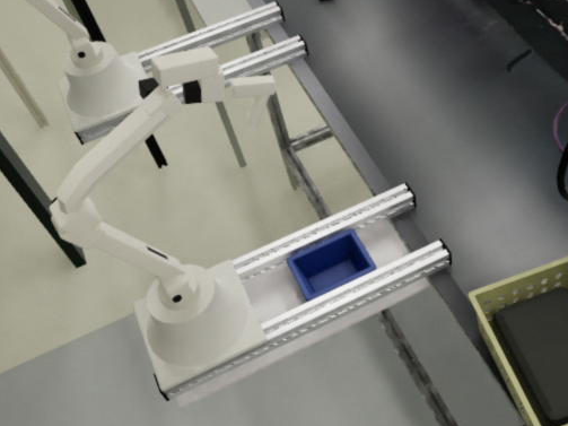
Operator: Looking at this photo, what's the depth of the small blue bin @ x=325, y=266, in centimeters? Roughly is fine.
Robot: The depth is 111 cm.
Operator: Please report the distance between the lens and the surface at x=548, y=346. In centimeters, please. Roughly is fine.
Robot: 87 cm.
Operator: Estimate depth: the surface at x=440, y=77. In centimeters, please. Roughly is fine.
Robot: Maybe 130 cm.
Operator: Which is closer to the camera if you compare the surface at x=361, y=156 and the surface at x=349, y=293?
Robot: The nearer one is the surface at x=349, y=293.
Operator: Report the depth value at the surface at x=394, y=274. In centimeters, please. Roughly is fine.
Robot: 103 cm from the camera.
Operator: Can you estimate how far the small blue bin @ x=325, y=266 is from the surface at x=518, y=158, in centimeters? Roughly is fine.
Robot: roughly 35 cm
